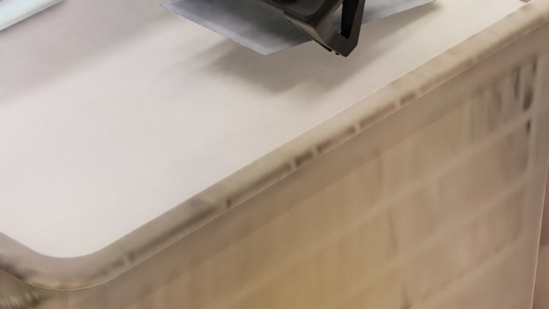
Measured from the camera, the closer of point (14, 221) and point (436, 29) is point (14, 221).
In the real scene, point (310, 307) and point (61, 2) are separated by 25 cm, point to point.
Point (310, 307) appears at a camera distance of 114 cm.
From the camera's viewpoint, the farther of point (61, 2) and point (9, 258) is point (61, 2).
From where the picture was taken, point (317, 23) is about 110 cm away.
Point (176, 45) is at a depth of 121 cm.
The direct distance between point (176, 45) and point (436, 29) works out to 15 cm.
